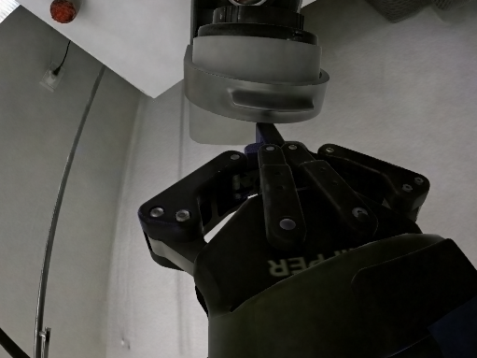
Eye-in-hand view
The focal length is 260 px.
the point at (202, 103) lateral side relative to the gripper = Left.
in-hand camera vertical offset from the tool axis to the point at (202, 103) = Up 0.7 inches.
